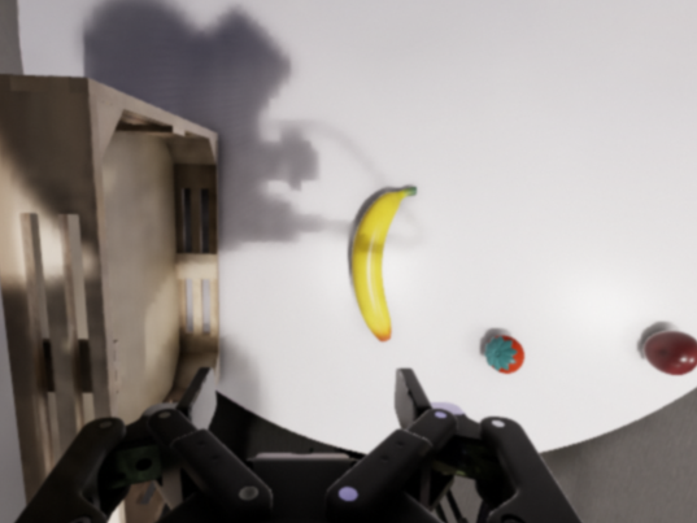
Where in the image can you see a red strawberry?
(499,357)

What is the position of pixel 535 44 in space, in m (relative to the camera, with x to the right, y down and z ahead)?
(0.201, -0.238, 0.474)

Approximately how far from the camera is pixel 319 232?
0.494 metres

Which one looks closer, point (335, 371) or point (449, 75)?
point (449, 75)

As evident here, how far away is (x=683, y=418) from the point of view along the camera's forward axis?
1.499 metres

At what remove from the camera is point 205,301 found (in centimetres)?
49.8

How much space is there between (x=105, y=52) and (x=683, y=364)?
2.416 feet

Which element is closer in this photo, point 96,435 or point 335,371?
point 96,435

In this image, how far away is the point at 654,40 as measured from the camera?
1.592ft

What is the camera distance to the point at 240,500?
10.4cm

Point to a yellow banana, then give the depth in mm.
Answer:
(375, 230), 461 mm

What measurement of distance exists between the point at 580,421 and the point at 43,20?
0.798m

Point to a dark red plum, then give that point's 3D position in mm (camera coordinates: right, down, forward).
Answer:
(665, 352), at (369, 106, 527)

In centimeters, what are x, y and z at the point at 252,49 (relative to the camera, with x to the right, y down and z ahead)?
(-10.7, -23.1, 44.6)

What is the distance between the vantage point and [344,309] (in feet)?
1.695

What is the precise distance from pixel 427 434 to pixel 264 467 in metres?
0.055

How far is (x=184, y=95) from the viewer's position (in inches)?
17.64

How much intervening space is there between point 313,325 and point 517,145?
1.041ft

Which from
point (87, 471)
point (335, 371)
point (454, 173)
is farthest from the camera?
point (335, 371)

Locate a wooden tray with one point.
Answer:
(118,299)

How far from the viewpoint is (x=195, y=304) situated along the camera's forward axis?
490 mm
